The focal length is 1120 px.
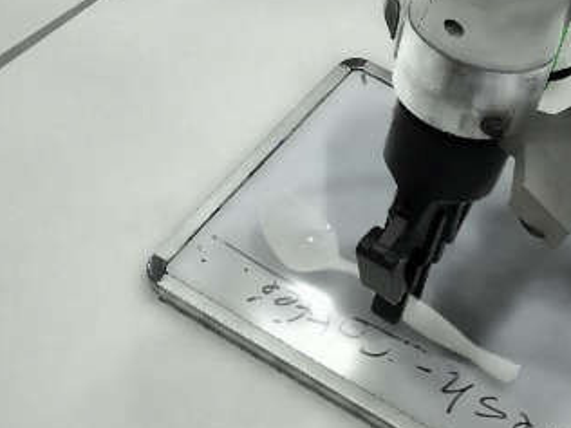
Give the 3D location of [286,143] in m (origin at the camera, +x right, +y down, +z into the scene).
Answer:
(0.001, -0.056, 0.887)

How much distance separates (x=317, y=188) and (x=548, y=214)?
29.7 centimetres

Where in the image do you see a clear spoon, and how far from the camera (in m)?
(302, 246), 0.800 m

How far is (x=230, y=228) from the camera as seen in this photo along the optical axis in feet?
2.733

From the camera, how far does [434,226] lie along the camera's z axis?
0.690 m

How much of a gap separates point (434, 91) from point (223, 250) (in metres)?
0.264

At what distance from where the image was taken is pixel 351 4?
3.314ft

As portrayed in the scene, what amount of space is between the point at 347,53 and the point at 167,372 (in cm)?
34.6

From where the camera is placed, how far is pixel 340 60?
0.965 meters

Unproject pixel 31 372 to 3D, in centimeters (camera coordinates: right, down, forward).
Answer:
(-17.0, 10.7, 77.1)

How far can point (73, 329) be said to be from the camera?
79.2 cm

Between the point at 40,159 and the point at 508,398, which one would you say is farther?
the point at 40,159

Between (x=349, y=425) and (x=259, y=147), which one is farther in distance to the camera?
(x=259, y=147)

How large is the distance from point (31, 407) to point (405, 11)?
1.176 ft

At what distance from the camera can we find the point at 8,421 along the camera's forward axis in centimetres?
74.8

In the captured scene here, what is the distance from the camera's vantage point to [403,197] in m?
0.669

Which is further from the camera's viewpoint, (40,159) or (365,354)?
(40,159)

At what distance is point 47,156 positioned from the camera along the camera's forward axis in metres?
0.892
